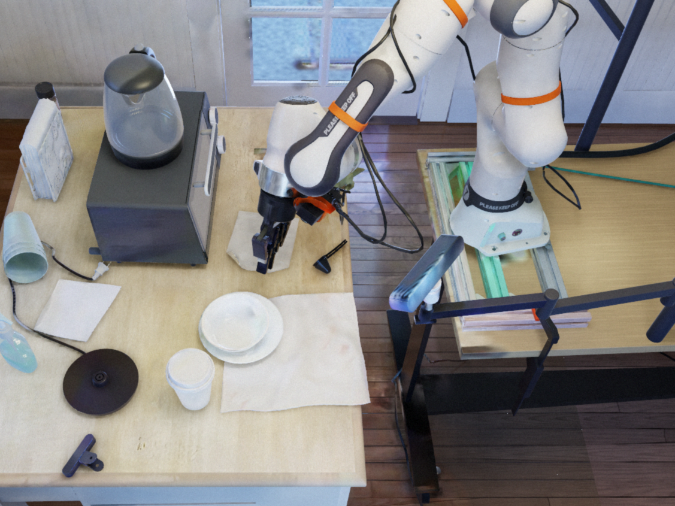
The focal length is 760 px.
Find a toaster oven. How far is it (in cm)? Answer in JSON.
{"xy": [142, 205], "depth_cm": 151.7}
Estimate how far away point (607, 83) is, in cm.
179.3
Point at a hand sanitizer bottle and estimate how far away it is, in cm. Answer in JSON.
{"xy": [27, 363], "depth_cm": 148.9}
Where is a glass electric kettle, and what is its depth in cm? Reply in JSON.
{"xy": [142, 131], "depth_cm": 148.7}
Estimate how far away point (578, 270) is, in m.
1.747
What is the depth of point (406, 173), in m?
3.132
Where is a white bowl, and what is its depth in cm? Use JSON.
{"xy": [238, 330], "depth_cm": 157.9}
